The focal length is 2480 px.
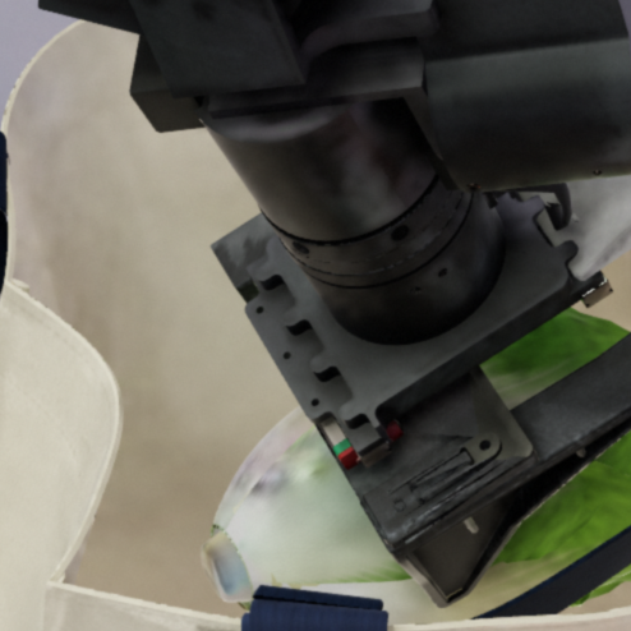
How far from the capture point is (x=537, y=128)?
61.8cm

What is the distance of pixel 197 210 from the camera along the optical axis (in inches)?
34.34

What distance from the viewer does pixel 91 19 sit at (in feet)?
2.021

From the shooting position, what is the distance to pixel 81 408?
0.726m

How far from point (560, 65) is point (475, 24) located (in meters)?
0.023

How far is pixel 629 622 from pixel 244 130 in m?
0.164

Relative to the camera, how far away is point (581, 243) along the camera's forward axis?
0.710 meters

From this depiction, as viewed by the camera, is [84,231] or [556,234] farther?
[84,231]

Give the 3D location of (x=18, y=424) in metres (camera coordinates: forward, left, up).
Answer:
(0.747, 0.090, -0.033)

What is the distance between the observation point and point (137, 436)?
34.89 inches

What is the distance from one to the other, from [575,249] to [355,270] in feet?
0.229

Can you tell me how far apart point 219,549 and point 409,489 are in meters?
0.100

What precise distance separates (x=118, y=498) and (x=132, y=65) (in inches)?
6.22

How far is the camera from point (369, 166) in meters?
0.647

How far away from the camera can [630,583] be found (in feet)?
3.170

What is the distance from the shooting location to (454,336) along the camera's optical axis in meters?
0.709

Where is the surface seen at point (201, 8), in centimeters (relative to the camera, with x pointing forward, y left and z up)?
(59.9, 2.7, 7.4)

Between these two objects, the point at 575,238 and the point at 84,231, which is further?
the point at 84,231

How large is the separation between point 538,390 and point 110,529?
0.613ft

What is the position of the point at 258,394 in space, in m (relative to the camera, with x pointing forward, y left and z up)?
(0.907, 0.021, -0.029)
